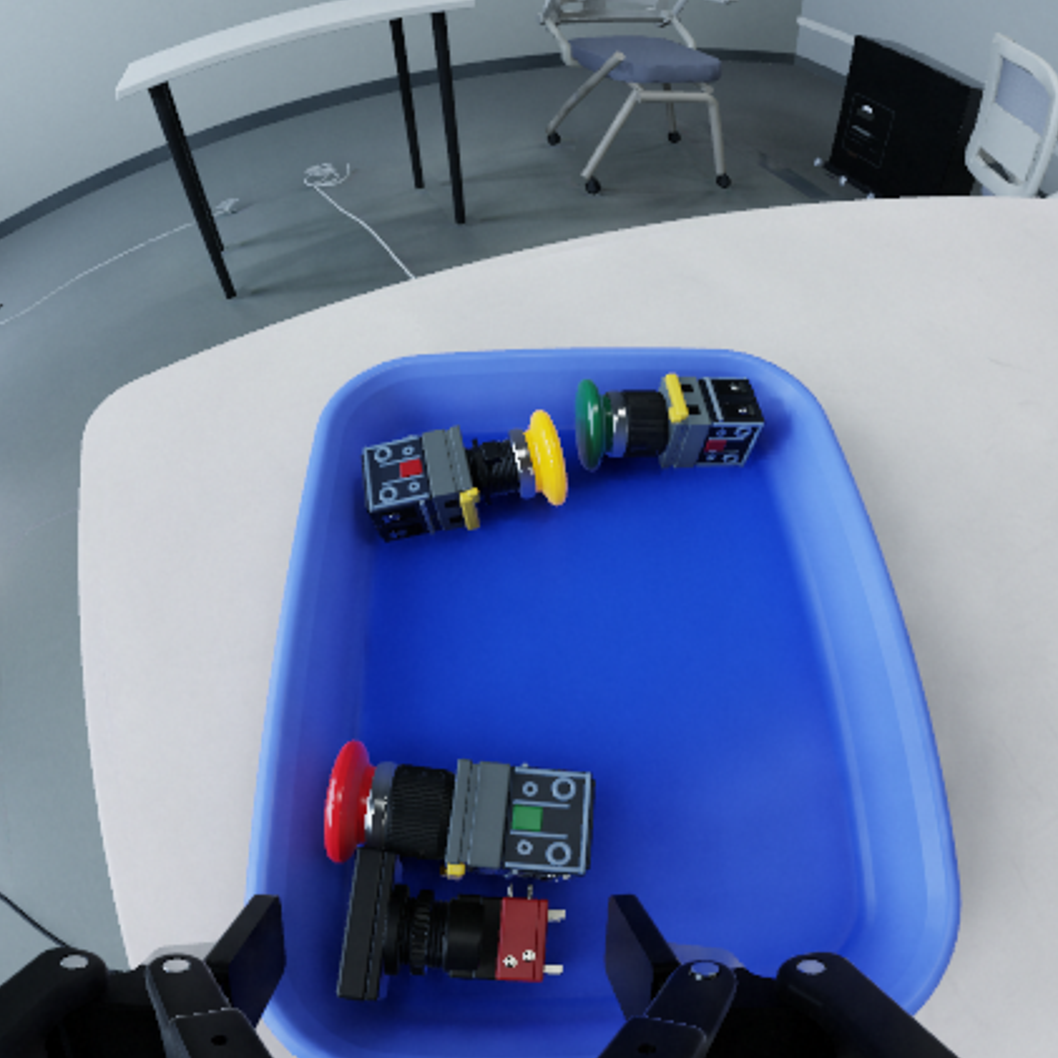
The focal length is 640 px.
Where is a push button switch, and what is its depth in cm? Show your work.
Position in the image: (418, 503)
Edge pixels: (365, 497), (562, 457)
Size in pixels = sqrt((562 - 365)^2 + (497 - 457)^2) = 201 px
True size ≈ 7.6 cm
Distance from the camera = focal length * true size / size in pixels = 640 * 7.6 / 201 = 24.2 cm
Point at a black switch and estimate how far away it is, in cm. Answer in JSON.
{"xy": [498, 926], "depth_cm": 16.5}
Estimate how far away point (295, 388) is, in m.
0.326
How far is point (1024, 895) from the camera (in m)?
0.156
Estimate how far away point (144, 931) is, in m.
0.187
